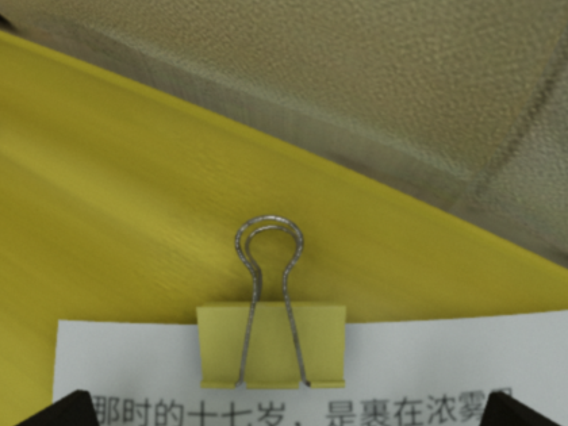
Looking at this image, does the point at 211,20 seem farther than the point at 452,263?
No

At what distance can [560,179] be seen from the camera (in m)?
0.154

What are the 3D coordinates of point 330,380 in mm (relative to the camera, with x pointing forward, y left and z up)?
(165, -16, -58)

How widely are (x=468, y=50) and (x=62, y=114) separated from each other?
0.181m

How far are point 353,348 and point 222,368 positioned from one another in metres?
0.046

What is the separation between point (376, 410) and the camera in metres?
0.162

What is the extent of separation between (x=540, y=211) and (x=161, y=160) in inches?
6.15

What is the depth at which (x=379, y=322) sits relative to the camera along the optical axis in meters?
0.179

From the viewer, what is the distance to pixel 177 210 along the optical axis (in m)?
0.198

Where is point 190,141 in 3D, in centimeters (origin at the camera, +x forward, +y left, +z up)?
(21.1, 4.1, 3.1)

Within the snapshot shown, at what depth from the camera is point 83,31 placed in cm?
22.6

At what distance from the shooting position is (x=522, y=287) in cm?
18.3

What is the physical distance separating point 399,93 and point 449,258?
0.070m

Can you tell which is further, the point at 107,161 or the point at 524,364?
the point at 107,161

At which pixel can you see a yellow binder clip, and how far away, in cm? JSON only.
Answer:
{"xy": [245, 333], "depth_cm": 16.0}

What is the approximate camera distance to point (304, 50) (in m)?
0.161

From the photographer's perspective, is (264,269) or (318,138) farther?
(318,138)

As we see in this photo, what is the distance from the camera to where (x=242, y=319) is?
6.32 inches
